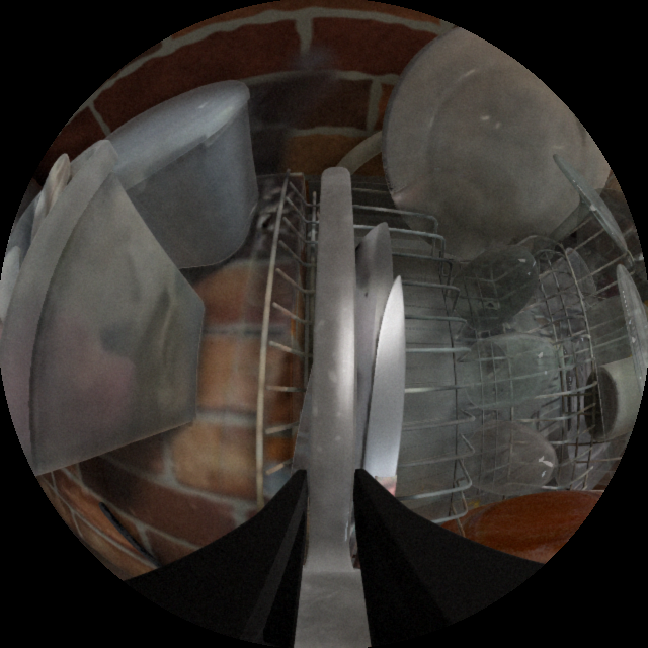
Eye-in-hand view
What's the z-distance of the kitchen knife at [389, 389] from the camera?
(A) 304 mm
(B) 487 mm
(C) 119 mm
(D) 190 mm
C
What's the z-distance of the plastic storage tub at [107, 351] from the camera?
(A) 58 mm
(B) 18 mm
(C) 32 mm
A
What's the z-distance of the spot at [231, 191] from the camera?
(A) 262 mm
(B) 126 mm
B
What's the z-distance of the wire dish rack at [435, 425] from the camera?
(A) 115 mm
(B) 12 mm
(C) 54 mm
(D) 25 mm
A
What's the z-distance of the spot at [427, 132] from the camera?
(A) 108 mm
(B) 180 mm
A
